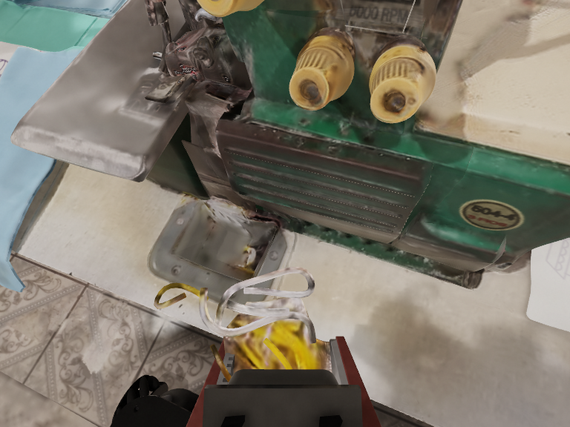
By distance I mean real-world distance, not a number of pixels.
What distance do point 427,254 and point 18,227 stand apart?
1.172 feet

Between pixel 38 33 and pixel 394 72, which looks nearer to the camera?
pixel 394 72

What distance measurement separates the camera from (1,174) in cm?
29.4

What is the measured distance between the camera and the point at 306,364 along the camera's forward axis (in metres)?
0.13

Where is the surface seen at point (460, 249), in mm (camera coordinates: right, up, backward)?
(116, -24, -202)

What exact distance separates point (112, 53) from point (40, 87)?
0.20m

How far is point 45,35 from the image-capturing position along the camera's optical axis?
0.40 metres

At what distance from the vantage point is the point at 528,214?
0.17m

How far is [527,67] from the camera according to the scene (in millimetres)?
155

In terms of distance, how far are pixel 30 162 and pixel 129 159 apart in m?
0.21

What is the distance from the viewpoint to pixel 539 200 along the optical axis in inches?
6.03

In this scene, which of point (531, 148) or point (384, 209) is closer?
point (531, 148)

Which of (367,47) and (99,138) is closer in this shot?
(367,47)

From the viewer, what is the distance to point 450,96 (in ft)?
0.50

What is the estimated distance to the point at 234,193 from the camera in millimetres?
263

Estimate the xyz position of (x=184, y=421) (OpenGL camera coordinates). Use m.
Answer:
(-0.211, -0.436, -0.640)
